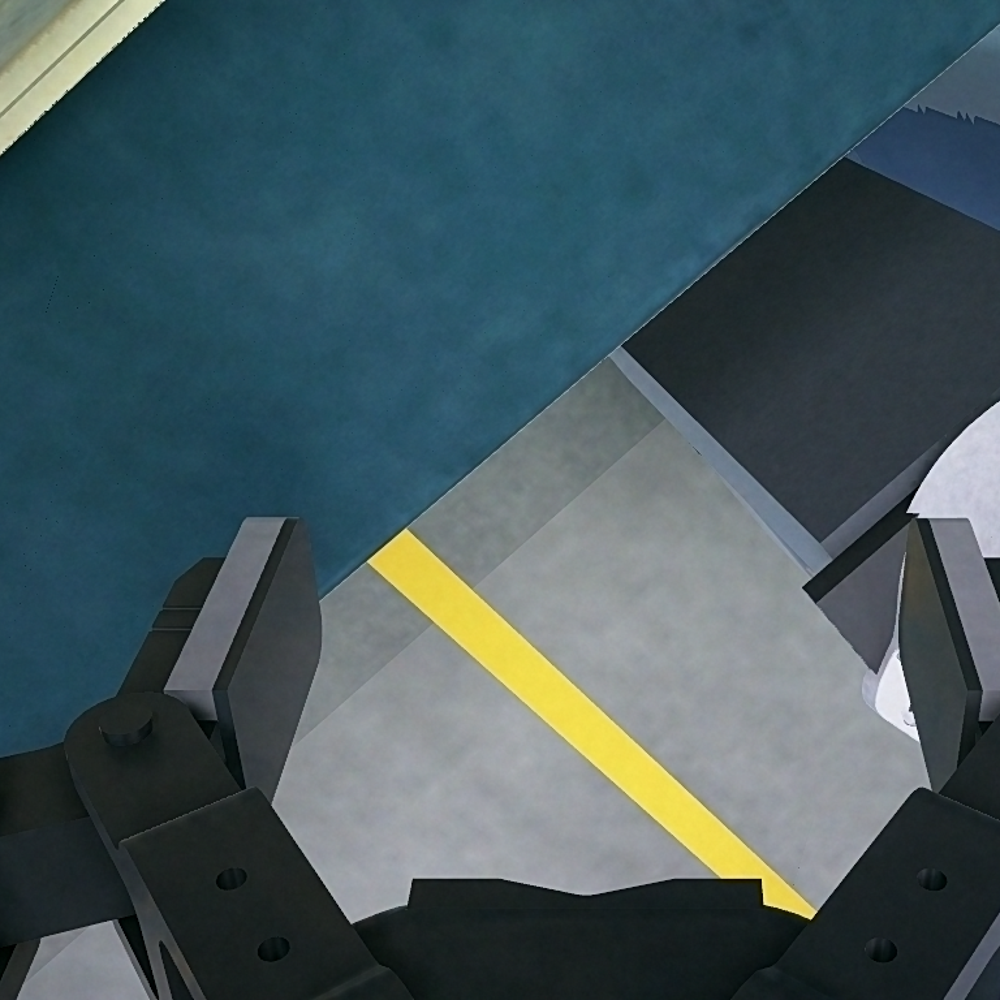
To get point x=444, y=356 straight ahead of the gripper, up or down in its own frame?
down

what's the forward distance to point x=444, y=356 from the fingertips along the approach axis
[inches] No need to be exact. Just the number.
9

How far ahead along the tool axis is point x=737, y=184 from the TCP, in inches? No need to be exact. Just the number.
11

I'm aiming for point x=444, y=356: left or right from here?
left

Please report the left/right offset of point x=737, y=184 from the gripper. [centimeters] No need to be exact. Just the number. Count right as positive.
3

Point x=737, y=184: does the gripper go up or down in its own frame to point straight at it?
down

